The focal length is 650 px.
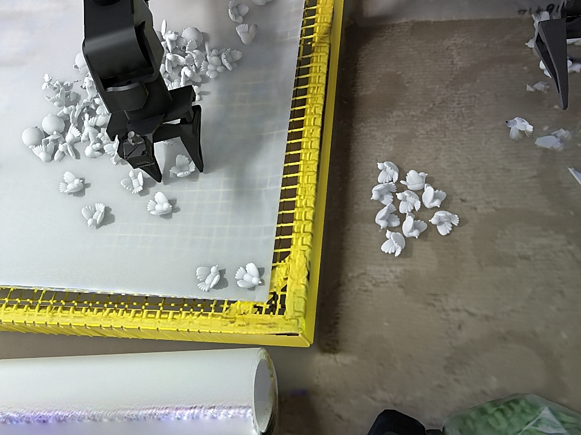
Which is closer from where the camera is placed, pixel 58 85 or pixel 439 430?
pixel 439 430

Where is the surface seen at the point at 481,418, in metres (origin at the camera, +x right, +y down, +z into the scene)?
(0.196, 0.207, 0.668)

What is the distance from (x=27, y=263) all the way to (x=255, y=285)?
1.018 ft

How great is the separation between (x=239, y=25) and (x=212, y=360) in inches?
17.61

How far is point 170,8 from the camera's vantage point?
37.44 inches

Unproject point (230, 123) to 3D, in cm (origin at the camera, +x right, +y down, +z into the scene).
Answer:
(-7.8, -12.2, 84.6)

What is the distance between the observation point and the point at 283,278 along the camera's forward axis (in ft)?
2.410

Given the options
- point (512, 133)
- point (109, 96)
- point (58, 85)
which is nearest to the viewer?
point (109, 96)

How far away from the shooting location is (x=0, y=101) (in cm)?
95.7

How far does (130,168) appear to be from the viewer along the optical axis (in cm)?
85.9

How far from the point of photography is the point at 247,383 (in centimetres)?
64.4

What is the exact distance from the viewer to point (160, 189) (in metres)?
0.834

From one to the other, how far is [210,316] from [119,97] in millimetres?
266

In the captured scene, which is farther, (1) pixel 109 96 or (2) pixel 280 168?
(2) pixel 280 168

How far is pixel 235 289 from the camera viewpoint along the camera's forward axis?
745 mm

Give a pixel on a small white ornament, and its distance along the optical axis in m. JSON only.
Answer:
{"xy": [229, 58], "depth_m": 0.866}

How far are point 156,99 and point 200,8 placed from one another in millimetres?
264

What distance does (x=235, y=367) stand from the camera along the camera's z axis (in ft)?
2.161
